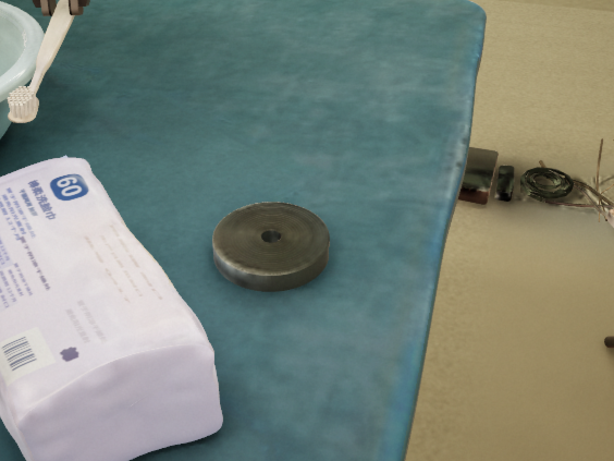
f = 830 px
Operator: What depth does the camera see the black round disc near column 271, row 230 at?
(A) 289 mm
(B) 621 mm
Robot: (B) 621 mm
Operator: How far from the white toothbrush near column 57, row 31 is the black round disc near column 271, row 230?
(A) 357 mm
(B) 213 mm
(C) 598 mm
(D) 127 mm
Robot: (B) 213 mm
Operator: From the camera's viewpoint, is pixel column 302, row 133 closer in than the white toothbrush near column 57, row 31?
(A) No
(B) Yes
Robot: (A) No
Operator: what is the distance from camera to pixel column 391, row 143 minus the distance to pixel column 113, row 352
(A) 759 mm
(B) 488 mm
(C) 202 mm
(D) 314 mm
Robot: (D) 314 mm
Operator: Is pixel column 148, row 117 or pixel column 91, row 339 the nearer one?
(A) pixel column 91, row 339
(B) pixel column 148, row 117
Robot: (A) pixel column 91, row 339
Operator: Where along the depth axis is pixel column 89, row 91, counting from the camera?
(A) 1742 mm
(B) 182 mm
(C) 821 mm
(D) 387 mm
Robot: (C) 821 mm
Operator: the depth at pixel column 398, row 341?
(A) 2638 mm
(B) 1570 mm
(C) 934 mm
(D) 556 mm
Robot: (D) 556 mm
